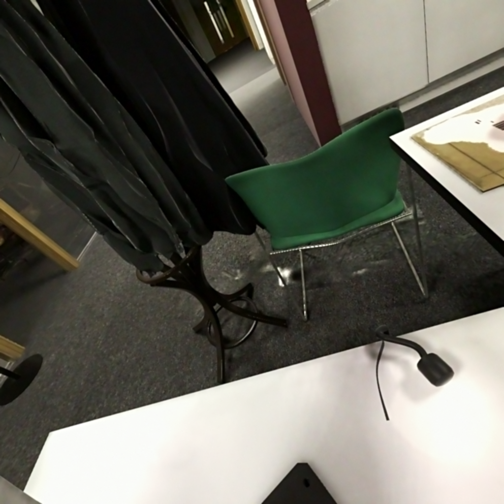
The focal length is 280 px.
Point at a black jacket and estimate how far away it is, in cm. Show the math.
Pixel: (145, 198)
Edges: (40, 177), (122, 105)
Size in the image = sqrt((122 - 40)^2 + (177 - 105)^2) = 109 px
Physical size: about 24.0 cm
Distance from the camera = focal length * physical size / size in the image = 280 * 24.0 / 109 = 61.7 cm
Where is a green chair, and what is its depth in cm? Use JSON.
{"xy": [293, 207], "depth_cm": 78.6}
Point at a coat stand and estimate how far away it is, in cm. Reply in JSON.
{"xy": [187, 278], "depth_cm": 111.1}
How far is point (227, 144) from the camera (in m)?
0.84
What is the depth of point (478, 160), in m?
0.41
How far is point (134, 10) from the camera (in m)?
0.61
